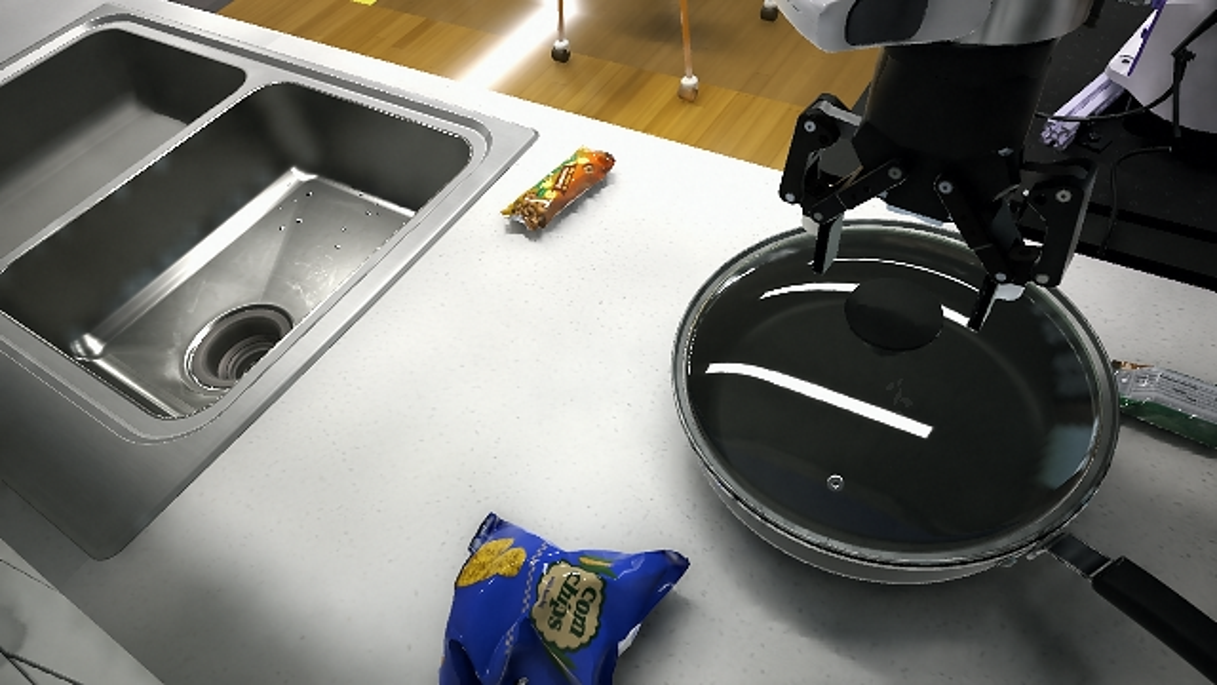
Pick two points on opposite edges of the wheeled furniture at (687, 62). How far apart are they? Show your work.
True size ~ 24.8 cm
Edge pixels: (687, 9), (687, 100)
Apparent size = 100 - 9 = 91 px
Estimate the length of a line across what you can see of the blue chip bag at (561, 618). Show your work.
True size ~ 11.3 cm
Edge pixels: (452, 595), (636, 634)
Apparent size = sqrt((636 - 452)**2 + (634 - 595)**2) = 188 px
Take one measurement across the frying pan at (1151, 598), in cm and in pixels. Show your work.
True size ~ 2.5 cm
Edge pixels: (1125, 614), (1151, 574)
Apparent size = sqrt((1151 - 1125)**2 + (614 - 574)**2) = 48 px
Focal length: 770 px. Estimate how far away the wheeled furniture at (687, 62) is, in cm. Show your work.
Depth = focal length * true size / apparent size = 770 * 24.8 / 91 = 209.8 cm
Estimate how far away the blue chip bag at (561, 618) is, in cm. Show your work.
Depth = focal length * true size / apparent size = 770 * 11.3 / 188 = 46.3 cm
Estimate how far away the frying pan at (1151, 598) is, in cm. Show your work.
Depth = focal length * true size / apparent size = 770 * 2.5 / 48 = 40.1 cm
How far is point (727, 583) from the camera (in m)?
0.494
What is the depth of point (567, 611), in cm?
43.1
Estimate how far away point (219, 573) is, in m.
0.544
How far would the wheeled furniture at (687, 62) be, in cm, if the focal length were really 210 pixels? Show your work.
Depth = focal length * true size / apparent size = 210 * 24.8 / 91 = 57.2 cm
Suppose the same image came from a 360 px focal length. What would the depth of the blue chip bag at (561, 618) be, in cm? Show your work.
Depth = focal length * true size / apparent size = 360 * 11.3 / 188 = 21.6 cm
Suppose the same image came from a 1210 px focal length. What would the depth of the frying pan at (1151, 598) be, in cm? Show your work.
Depth = focal length * true size / apparent size = 1210 * 2.5 / 48 = 63.0 cm
